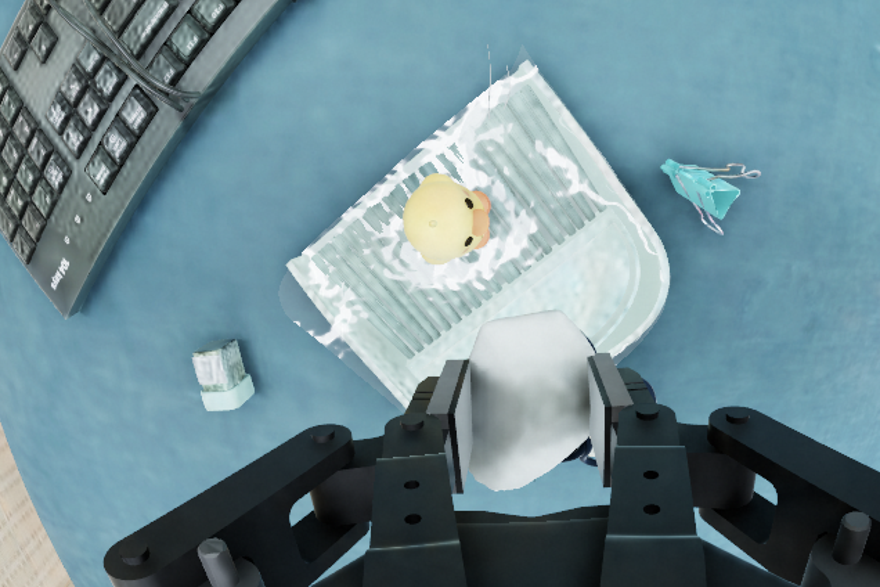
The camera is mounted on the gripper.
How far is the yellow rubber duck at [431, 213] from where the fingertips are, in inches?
3.3

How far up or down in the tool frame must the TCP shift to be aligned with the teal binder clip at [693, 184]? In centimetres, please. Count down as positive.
-5.5

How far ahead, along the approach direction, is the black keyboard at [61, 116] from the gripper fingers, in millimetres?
74

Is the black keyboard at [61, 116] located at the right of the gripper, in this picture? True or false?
False

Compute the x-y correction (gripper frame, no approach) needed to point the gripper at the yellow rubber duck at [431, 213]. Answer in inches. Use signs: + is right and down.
[-1.4, -1.8]

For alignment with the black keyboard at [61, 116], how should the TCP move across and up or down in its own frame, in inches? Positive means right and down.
[-9.5, -3.8]

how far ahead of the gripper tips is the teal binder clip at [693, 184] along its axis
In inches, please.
3.3

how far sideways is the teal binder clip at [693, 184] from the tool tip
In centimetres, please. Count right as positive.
+7.1

